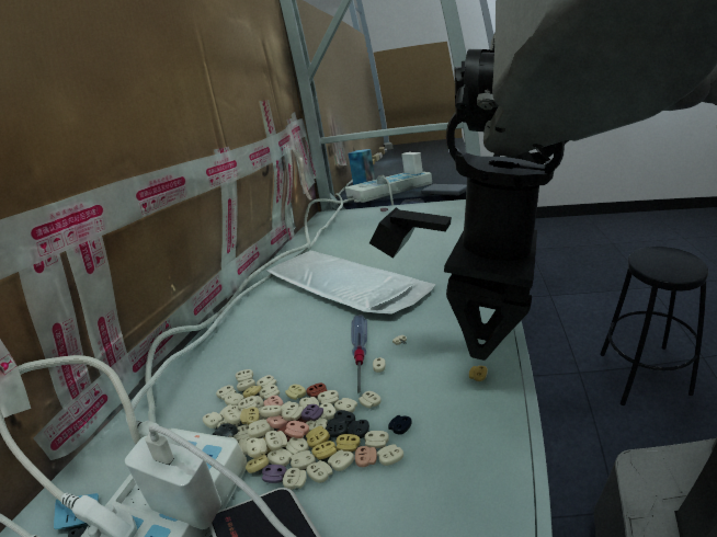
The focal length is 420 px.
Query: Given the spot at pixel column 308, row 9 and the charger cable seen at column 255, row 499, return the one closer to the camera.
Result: The charger cable seen at column 255, row 499.
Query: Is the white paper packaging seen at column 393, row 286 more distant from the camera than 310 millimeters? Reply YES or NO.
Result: YES.
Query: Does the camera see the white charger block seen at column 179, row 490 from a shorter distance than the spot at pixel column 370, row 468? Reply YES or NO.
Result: YES.
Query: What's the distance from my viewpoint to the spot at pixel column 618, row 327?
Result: 1633 millimeters.
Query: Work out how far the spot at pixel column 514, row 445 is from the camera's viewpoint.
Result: 293 millimeters.
